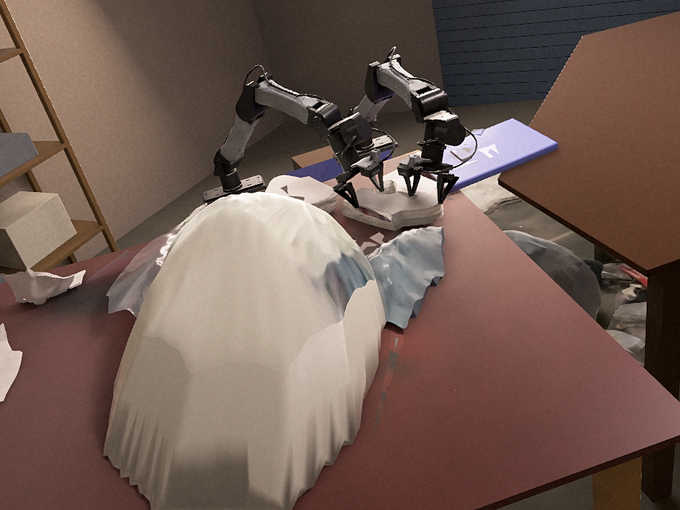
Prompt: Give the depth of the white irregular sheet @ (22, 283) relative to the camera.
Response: 1.8 meters.

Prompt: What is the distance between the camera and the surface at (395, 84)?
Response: 1.8 meters.

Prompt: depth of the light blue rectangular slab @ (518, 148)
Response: 2.0 meters.

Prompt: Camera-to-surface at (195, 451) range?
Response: 1.2 meters.

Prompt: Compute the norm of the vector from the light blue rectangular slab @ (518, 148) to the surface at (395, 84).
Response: 0.5 meters.

